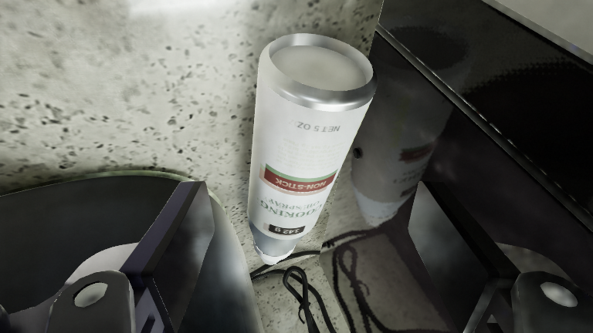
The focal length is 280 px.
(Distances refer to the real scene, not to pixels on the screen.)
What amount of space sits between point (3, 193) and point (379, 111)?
0.19m

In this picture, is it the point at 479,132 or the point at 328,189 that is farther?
the point at 328,189

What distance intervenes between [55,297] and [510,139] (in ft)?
0.38

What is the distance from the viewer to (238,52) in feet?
0.44

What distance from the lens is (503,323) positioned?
5.6 cm

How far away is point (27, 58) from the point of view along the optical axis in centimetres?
10.5

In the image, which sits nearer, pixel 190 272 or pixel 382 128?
pixel 190 272

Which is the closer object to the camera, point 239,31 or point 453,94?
point 453,94

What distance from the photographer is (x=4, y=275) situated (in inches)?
4.60

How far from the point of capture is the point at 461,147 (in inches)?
3.75

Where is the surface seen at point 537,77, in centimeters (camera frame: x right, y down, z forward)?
(5.8, -2.2, 6.8)

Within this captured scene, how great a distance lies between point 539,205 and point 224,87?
0.441ft

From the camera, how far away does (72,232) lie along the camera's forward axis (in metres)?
0.13

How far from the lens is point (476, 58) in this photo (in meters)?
0.08

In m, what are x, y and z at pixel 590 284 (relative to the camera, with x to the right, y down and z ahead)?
(0.073, 0.029, 0.070)

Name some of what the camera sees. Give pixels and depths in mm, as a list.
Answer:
- white spray can (290, 108): 112 mm
- black cable (311, 327): 321 mm

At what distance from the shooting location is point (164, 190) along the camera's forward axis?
0.539 feet

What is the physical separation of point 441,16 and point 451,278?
0.08 metres
